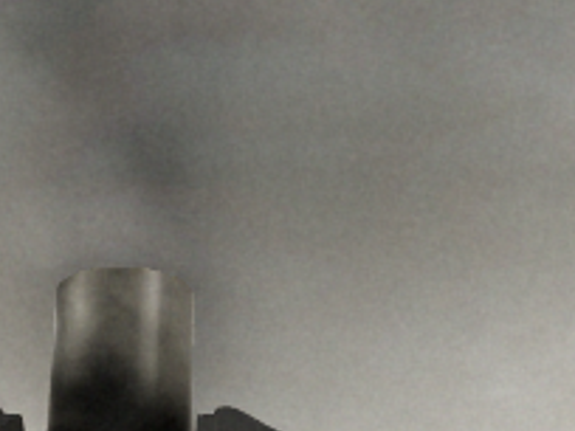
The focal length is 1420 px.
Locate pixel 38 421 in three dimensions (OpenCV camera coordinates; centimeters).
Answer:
(-2.2, 1.8, 12.4)

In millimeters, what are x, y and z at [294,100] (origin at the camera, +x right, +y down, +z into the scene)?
(0, -6, 75)

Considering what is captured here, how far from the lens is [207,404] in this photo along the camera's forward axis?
0.12m

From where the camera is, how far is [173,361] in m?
0.09

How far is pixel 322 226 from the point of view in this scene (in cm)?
8.9

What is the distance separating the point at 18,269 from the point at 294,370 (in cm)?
2.7

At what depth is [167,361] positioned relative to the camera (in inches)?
3.66

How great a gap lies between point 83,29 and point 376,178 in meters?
0.02

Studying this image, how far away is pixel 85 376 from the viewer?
9.1 centimetres

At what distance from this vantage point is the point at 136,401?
0.297ft

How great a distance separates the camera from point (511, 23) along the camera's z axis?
6.9cm

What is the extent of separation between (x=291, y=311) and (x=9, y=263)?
0.02 m

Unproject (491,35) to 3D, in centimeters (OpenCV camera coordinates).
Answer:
(1.0, -0.9, 7.0)

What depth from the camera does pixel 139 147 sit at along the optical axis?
80 millimetres

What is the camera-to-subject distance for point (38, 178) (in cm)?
8.3
